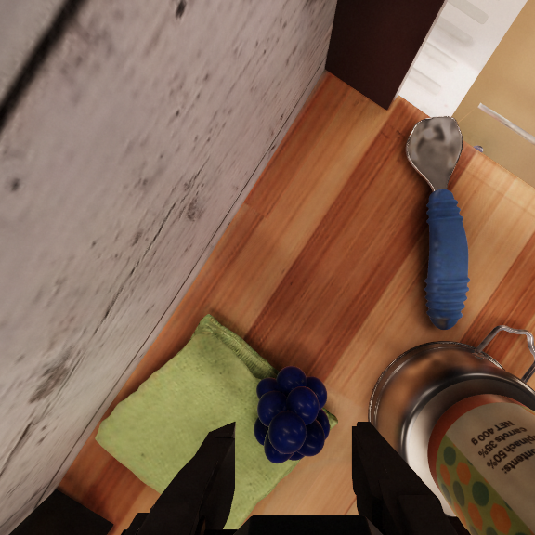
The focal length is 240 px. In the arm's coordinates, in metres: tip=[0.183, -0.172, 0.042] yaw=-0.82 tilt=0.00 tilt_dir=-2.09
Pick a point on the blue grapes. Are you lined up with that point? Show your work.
Blue grapes: pixel (280, 424)
Where the gripper would land: (292, 446)
Offset right in the picture ≈ -0.006 m
Offset up in the picture ≈ 0.008 m
Picture right, in the arm's axes = (cos(yaw), sin(yaw)) = (cos(-0.82), sin(-0.82)) = (0.682, -0.731)
Picture up, in the arm's axes = (-sin(yaw), cos(yaw)) = (0.731, 0.682)
Move = offset right · picture right + offset up · picture up = -0.006 · (0.682, -0.731) + 0.008 · (0.731, 0.682) = (0.002, 0.010) m
Goal = tip + move = (0.183, -0.172) + (0.002, 0.010) = (0.185, -0.162) m
Length of the move = √(0.002² + 0.010²) = 0.010 m
Lined up (within 0.02 m)? 0.010 < 0.02, so yes
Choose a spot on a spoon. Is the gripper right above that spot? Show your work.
Spoon: pixel (423, 146)
Where the gripper would land: (292, 446)
Offset right in the picture ≈ 0.082 m
Offset up in the picture ≈ 0.157 m
Picture right, in the arm's axes = (cos(yaw), sin(yaw)) = (cos(-0.82), sin(-0.82)) = (0.682, -0.731)
Picture up, in the arm's axes = (-sin(yaw), cos(yaw)) = (0.731, 0.682)
Move = offset right · picture right + offset up · picture up = 0.082 · (0.682, -0.731) + 0.157 · (0.731, 0.682) = (0.171, 0.047) m
Goal = tip + move = (0.183, -0.172) + (0.171, 0.047) = (0.354, -0.125) m
Length of the move = √(0.171² + 0.047²) = 0.177 m
Lined up (within 0.02 m)? 0.177 ≥ 0.02, so no
